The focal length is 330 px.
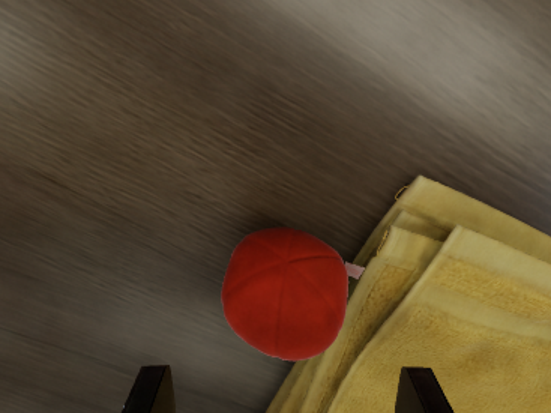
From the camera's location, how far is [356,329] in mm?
165

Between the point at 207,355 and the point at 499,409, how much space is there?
0.159 meters

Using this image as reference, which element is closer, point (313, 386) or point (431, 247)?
point (431, 247)

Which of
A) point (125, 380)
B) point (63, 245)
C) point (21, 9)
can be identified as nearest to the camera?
point (21, 9)

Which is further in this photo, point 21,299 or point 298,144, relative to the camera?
point 21,299

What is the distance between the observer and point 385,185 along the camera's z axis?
0.153 m

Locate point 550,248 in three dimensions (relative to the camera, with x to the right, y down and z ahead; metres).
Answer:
(0.134, 0.020, 0.165)

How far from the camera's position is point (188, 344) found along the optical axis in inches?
7.19

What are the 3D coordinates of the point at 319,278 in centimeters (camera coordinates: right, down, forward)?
(1.6, 2.6, 12.1)

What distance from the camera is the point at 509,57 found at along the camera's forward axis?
13.5cm

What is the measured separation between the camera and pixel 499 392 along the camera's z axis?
0.581 ft

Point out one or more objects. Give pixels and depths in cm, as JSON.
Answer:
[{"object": "red tomato toy", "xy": [287, 275], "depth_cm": 11.8}]

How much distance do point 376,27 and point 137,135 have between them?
10.7 cm

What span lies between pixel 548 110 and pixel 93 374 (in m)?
0.260

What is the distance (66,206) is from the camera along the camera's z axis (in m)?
0.152

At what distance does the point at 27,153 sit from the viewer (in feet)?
0.470

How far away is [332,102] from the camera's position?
14.0cm

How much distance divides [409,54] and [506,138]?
59 millimetres
